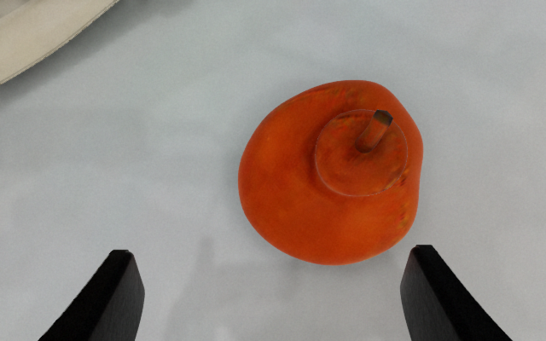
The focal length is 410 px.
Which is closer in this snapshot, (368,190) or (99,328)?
(99,328)

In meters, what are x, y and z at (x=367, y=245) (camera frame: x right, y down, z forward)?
(0.041, 0.032, 0.175)

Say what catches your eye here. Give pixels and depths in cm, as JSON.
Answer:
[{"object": "orange", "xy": [328, 198], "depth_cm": 16.3}]

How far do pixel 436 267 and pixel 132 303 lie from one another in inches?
3.36

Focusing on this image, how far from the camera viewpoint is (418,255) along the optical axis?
0.372ft

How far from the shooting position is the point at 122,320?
11.0 cm

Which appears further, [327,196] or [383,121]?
[327,196]

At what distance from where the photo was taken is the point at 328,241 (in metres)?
0.173

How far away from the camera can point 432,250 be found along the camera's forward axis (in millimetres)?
115

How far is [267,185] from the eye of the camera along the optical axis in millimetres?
176

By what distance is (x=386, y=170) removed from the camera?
14.8 cm

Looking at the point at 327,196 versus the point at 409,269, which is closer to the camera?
the point at 409,269

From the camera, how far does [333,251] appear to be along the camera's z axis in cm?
17.6

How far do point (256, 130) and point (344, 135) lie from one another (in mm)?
55

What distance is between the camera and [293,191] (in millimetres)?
169

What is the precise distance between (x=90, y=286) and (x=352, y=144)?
98 mm

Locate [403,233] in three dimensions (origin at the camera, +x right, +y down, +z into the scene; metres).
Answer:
(0.059, 0.028, 0.183)

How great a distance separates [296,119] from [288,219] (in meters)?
0.043
